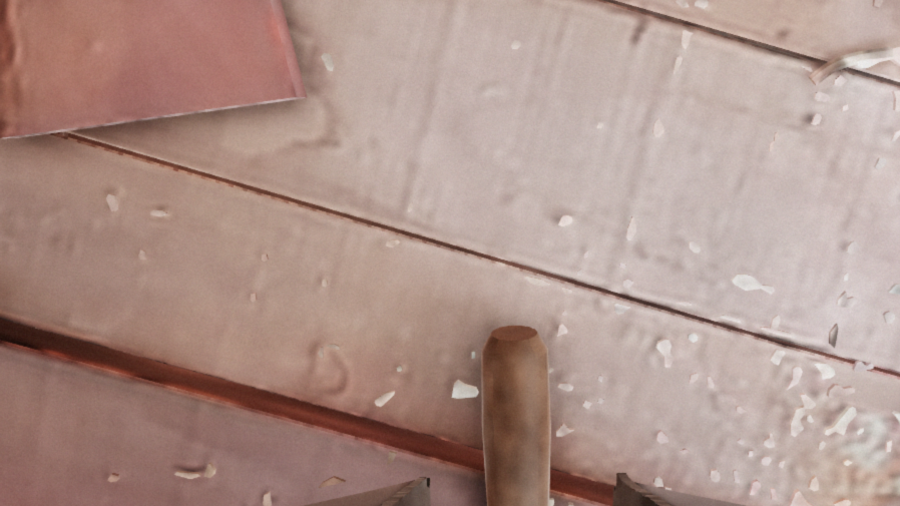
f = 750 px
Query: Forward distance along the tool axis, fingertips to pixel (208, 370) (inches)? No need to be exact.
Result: Close to 2 in.
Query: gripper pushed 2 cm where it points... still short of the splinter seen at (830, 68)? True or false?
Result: True
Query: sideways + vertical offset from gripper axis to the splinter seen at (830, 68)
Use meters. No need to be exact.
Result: Go 0.10 m to the right and 0.12 m up.
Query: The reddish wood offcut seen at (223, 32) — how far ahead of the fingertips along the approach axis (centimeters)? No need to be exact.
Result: About 3 cm.
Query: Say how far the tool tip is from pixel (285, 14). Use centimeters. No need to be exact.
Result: Looks like 16 cm.
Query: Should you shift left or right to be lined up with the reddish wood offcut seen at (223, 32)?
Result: Pretty sure it's left.
